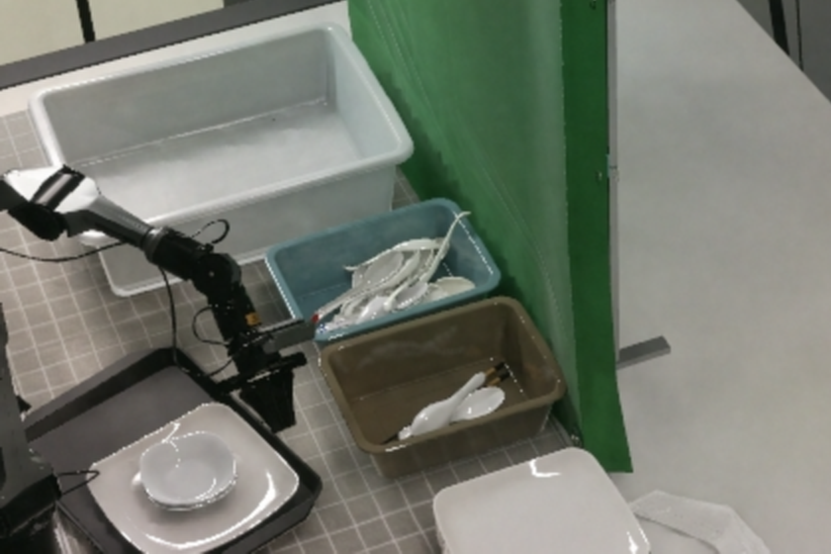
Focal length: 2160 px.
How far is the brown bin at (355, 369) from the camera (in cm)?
299.6
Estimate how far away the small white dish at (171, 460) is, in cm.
286.5
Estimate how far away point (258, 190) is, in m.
3.184
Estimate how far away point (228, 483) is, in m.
2.866
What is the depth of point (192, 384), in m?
3.082
